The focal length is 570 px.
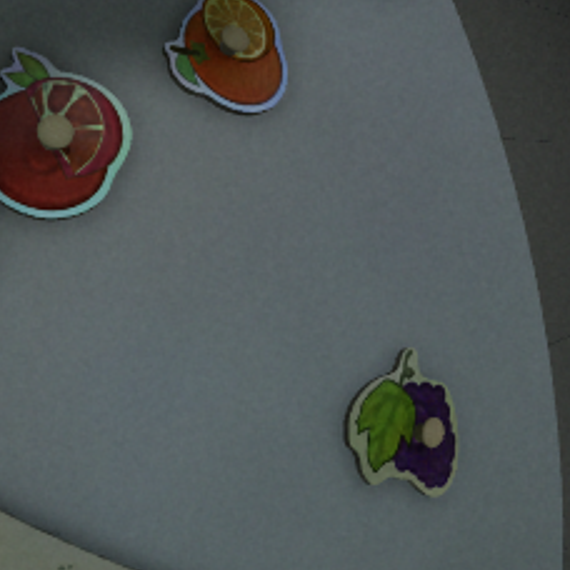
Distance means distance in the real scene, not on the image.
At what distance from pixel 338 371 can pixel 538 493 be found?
15.6 cm

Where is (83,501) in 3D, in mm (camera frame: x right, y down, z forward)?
(-62, 74, 174)

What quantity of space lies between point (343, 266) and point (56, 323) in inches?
4.76

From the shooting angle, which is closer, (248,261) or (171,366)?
(171,366)

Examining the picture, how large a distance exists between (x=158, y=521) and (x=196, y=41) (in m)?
0.190

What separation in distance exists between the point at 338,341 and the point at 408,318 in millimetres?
41

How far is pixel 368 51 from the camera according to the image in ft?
0.929

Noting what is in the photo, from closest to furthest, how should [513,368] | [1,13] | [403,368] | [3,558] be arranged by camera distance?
1. [3,558]
2. [1,13]
3. [403,368]
4. [513,368]

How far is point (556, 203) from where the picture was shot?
1.669m

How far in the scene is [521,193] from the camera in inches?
62.03

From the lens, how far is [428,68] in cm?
30.6

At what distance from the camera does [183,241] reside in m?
0.209

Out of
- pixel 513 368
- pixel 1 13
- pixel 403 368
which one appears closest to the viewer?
pixel 1 13

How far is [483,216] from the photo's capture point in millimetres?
301

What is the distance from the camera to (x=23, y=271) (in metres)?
0.177

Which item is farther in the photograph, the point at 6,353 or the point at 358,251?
the point at 358,251

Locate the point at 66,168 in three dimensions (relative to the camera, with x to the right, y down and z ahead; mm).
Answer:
(-76, -40, 187)

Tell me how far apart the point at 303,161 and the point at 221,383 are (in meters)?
0.102

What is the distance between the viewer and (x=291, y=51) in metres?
0.256

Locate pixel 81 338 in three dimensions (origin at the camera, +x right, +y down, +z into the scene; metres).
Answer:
(-0.067, 0.019, 0.183)

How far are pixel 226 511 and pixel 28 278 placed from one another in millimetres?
109

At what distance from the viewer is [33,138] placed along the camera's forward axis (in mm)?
182

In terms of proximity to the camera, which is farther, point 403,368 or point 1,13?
point 403,368
